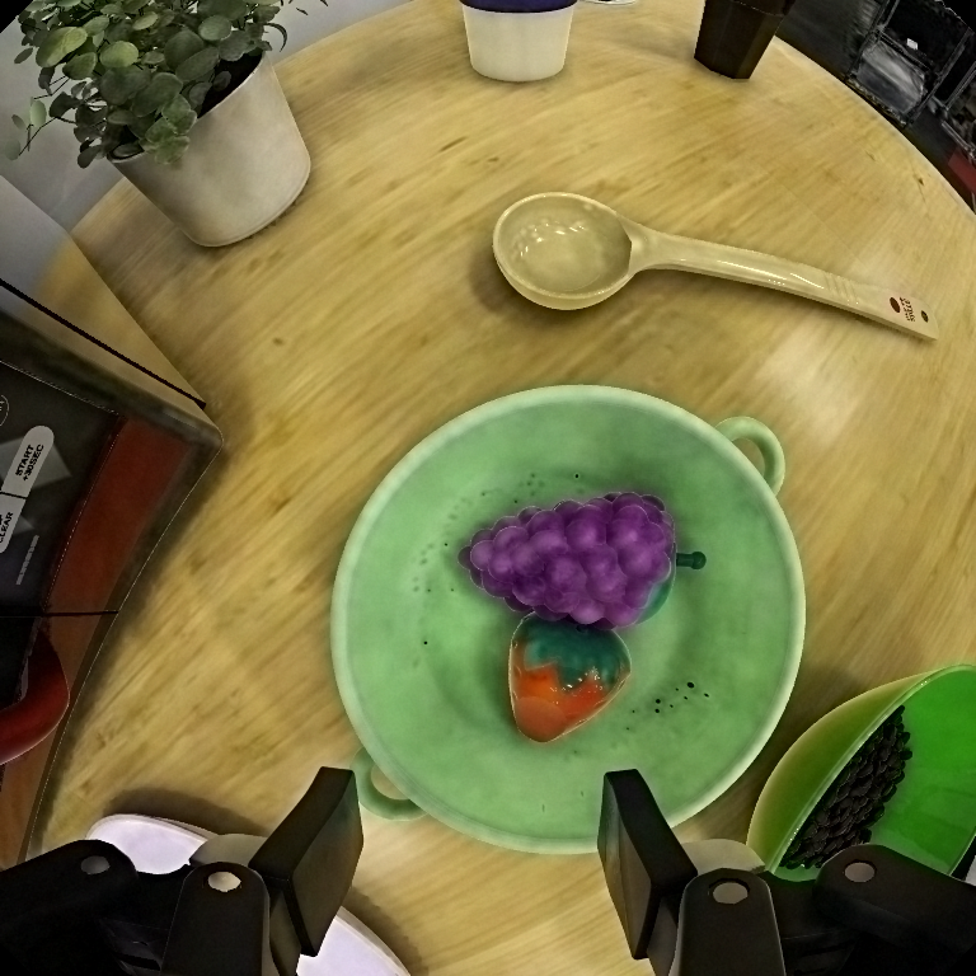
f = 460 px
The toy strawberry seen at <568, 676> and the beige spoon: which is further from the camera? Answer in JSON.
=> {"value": "beige spoon"}
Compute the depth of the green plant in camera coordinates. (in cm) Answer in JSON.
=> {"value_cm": 16.3}
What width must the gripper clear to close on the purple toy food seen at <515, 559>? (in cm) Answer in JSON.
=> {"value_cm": 4.3}
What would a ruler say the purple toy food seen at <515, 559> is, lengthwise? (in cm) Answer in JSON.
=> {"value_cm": 7.3}
